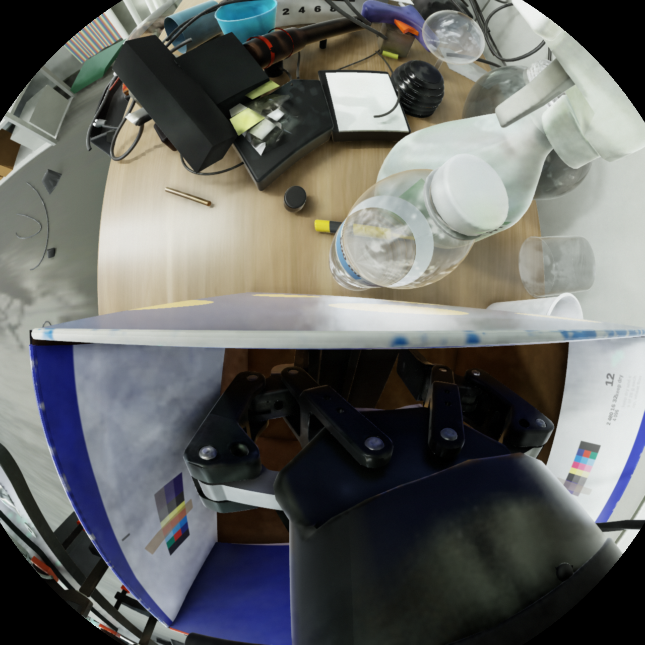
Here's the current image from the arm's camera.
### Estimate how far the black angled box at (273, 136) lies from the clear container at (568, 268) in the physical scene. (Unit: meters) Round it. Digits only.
0.35

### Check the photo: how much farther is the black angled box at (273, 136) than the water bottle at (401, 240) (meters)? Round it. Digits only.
0.12

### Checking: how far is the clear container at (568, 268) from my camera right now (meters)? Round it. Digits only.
0.20

